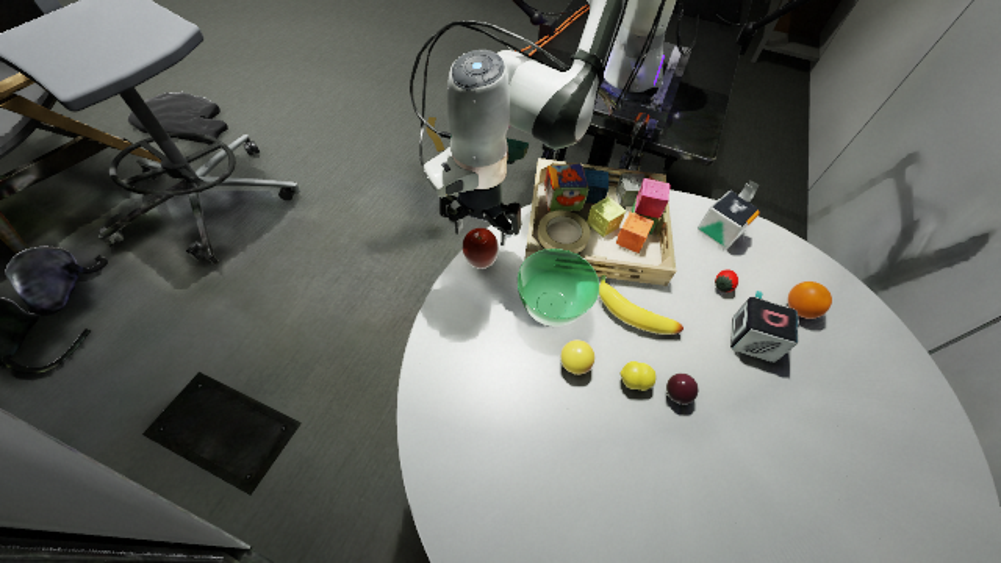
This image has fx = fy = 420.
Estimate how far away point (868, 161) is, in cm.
167.1
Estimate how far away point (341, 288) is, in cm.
169.6
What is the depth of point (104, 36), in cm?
134.9
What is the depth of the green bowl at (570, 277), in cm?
77.3
